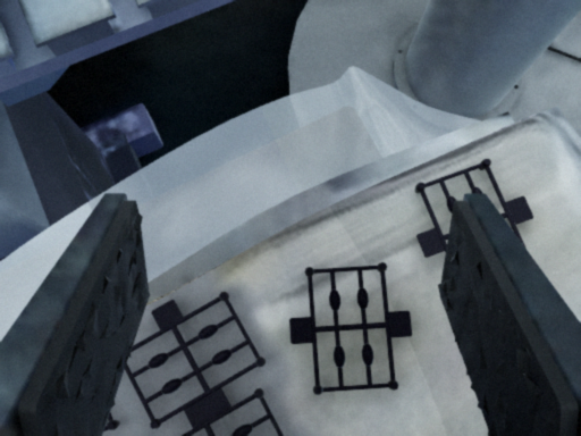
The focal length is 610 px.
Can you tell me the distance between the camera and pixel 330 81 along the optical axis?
920 mm

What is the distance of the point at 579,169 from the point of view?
335 millimetres

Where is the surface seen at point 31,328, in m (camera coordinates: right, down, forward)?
(-0.034, 0.014, 0.079)

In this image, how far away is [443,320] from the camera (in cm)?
32.2

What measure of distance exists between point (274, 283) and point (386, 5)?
73.9cm

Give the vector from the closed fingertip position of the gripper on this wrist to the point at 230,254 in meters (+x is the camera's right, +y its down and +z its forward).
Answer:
(-0.038, 0.017, 0.261)

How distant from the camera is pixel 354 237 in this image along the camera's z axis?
0.331 m

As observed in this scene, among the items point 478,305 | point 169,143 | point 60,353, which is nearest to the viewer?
point 60,353

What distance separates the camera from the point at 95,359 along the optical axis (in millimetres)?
88

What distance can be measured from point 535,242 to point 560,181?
38 mm

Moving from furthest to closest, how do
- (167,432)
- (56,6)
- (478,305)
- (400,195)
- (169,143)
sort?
(169,143), (400,195), (167,432), (56,6), (478,305)

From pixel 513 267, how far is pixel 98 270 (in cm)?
6.2

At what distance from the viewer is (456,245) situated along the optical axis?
0.110m

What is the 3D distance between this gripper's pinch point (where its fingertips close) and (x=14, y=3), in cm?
15.1

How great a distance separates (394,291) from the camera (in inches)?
12.80

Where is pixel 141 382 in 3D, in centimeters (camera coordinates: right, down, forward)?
(-7.7, 8.4, 31.3)

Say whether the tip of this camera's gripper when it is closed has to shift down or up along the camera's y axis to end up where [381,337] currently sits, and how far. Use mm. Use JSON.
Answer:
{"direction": "down", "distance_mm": 57}

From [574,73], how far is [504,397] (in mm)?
964

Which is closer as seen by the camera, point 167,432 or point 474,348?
point 474,348

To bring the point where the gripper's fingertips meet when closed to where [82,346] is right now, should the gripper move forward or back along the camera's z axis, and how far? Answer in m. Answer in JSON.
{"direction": "back", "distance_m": 0.036}

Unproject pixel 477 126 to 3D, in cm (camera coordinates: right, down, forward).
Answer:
(12.2, -6.0, 39.9)

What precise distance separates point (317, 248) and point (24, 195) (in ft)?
0.691

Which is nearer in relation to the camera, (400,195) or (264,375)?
(264,375)

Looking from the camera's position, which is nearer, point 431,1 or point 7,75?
point 7,75

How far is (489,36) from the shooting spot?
674 millimetres

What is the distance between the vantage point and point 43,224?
16.66 inches

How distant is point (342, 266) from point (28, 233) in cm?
22.0
